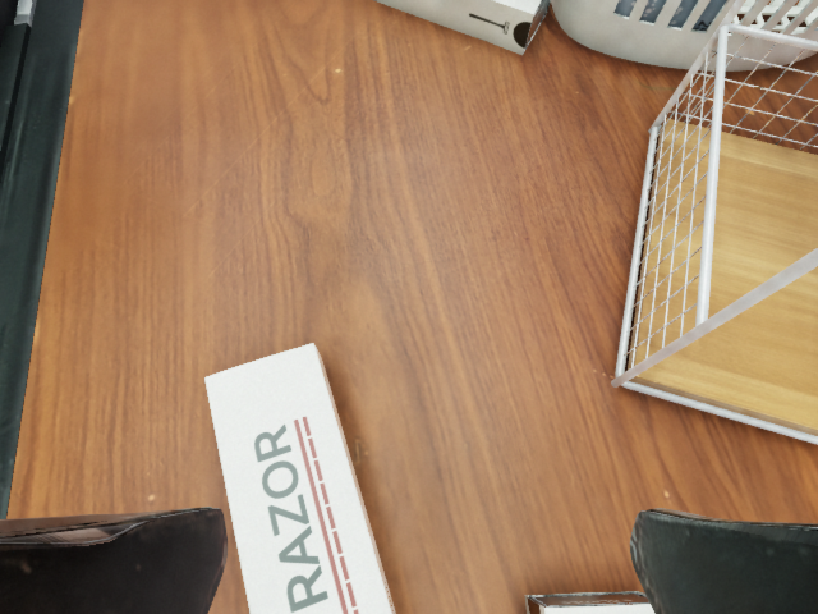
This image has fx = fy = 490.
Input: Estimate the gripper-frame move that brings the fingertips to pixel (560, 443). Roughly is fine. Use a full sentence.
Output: It's 8 cm to the right, 10 cm down and 15 cm forward in the gripper's frame.
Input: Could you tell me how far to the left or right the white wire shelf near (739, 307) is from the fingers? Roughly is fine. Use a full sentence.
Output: The left/right displacement of the white wire shelf near (739, 307) relative to the tool tip is 12 cm to the right.
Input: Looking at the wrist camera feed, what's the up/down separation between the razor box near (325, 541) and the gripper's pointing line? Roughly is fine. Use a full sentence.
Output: For the arm to point straight at the razor box near (325, 541), its up/down shift in the gripper's own frame is 11 cm down.
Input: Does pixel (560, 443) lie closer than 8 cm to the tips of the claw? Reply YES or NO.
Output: NO.
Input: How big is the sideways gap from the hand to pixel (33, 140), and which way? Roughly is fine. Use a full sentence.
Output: Seen from the wrist camera, pixel (33, 140) is offset from the fingertips by 26 cm to the left.
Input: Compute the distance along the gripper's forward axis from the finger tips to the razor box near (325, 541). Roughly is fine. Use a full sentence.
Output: Measured along the approach axis, the fingertips are short of the razor box near (325, 541) by 9 cm.
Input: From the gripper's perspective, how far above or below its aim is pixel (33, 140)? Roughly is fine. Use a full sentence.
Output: The TCP, moving up or down in the tool frame to center on pixel (33, 140), needs to go 5 cm up.
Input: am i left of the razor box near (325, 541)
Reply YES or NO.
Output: NO.
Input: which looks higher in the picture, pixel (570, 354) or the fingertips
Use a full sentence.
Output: In the picture, pixel (570, 354) appears higher than the fingertips.
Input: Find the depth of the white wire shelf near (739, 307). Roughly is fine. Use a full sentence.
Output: From the lens, the white wire shelf near (739, 307) is about 18 cm away.
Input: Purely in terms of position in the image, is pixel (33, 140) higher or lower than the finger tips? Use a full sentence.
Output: In the image, pixel (33, 140) appears higher than the finger tips.
